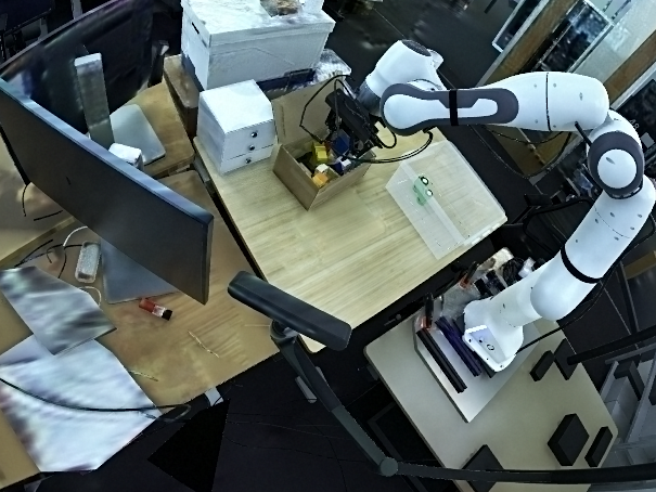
less depth (the monitor at column 65, row 162 vs the clear plastic bin at column 463, row 223)	The monitor.
point column 275, row 422 range from camera	56.9 in.
point column 583, row 386 range from camera	40.4 in.
point column 120, row 103 range from camera	36.6 in.
camera proximity point column 114, row 484 vs point column 214, row 421	Point column 214, row 421.
farther from lens, point column 167, row 435 or point column 4, row 233	Point column 167, row 435.
d(the clear plastic bin at column 463, row 223, the monitor at column 65, row 162)	44.1 in.
